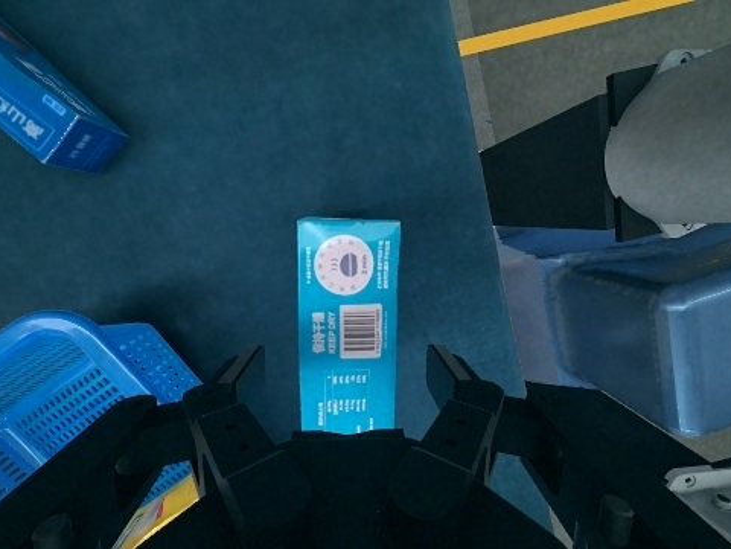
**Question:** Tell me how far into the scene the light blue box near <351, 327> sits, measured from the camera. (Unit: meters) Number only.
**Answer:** 0.158

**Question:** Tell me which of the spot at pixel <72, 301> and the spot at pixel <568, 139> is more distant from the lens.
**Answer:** spot at pixel <568, 139>

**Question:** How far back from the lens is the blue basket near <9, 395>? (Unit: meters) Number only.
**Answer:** 0.276

